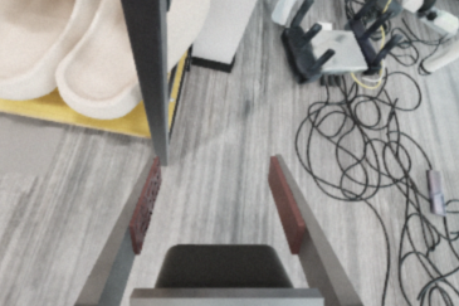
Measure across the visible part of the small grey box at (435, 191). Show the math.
Real size ~ 13.0 cm
Edges: (432, 170), (439, 216)
Size in the image = sqrt((439 - 432)**2 + (216 - 170)**2) = 47 px
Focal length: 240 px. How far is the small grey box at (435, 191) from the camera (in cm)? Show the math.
Depth = focal length * real size / size in the image = 240 * 13.0 / 47 = 66.4 cm
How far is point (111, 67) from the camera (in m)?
0.296
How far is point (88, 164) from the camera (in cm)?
56.2
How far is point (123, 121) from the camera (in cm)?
50.2
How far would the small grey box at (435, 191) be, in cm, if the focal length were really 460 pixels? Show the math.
Depth = focal length * real size / size in the image = 460 * 13.0 / 47 = 127.2 cm
